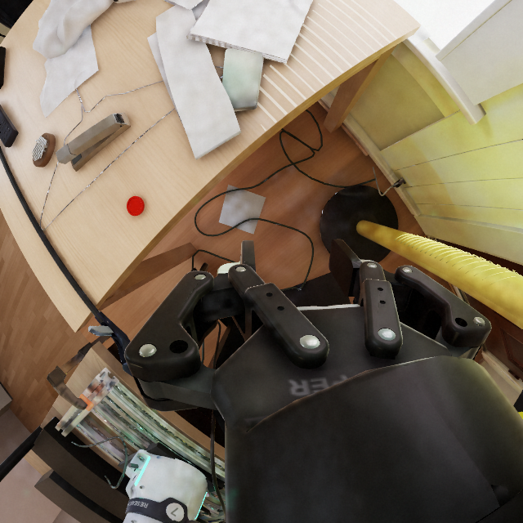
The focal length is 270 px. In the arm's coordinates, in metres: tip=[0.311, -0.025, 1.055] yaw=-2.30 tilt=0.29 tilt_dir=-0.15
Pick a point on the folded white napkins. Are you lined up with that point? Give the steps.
Folded white napkins: pixel (249, 29)
Where the gripper would land: (287, 212)
Error right in the picture ≈ -0.056 m
Error up in the picture ≈ 0.313 m
Picture right, in the arm's axes = (cos(yaw), sin(yaw)) = (cos(-2.30), sin(-2.30)) = (-0.666, -0.746)
Picture up, in the arm's axes = (-sin(yaw), cos(yaw)) = (0.746, -0.666)
Move = error right × picture right + error up × picture up = -0.056 × (-0.666, -0.746) + 0.313 × (0.746, -0.666) = (0.271, -0.167) m
Goal = tip + move = (0.311, -0.025) + (0.271, -0.167) = (0.582, -0.192) m
Distance to move = √(0.271² + (-0.167)²) = 0.318 m
Lined up (within 0.02 m)? 0.318 ≥ 0.02, so no
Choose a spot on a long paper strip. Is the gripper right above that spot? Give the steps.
Long paper strip: pixel (189, 60)
Where the gripper would land: (287, 212)
Error right in the picture ≈ -0.146 m
Error up in the picture ≈ 0.260 m
Picture right, in the arm's axes = (cos(yaw), sin(yaw)) = (cos(-2.30), sin(-2.30)) = (-0.666, -0.746)
Picture up, in the arm's axes = (-sin(yaw), cos(yaw)) = (0.746, -0.666)
Move = error right × picture right + error up × picture up = -0.146 × (-0.666, -0.746) + 0.260 × (0.746, -0.666) = (0.291, -0.064) m
Goal = tip + move = (0.311, -0.025) + (0.291, -0.064) = (0.602, -0.089) m
Distance to move = √(0.291² + (-0.064)²) = 0.298 m
Lined up (within 0.02 m)? 0.298 ≥ 0.02, so no
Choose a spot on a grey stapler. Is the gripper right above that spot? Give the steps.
Grey stapler: pixel (113, 129)
Where the gripper would land: (287, 212)
Error right in the picture ≈ -0.273 m
Error up in the picture ≈ 0.163 m
Picture right, in the arm's axes = (cos(yaw), sin(yaw)) = (cos(-2.30), sin(-2.30)) = (-0.666, -0.746)
Picture up, in the arm's axes = (-sin(yaw), cos(yaw)) = (0.746, -0.666)
Move = error right × picture right + error up × picture up = -0.273 × (-0.666, -0.746) + 0.163 × (0.746, -0.666) = (0.303, 0.095) m
Goal = tip + move = (0.311, -0.025) + (0.303, 0.095) = (0.614, 0.070) m
Distance to move = √(0.303² + 0.095²) = 0.318 m
Lined up (within 0.02 m)? 0.318 ≥ 0.02, so no
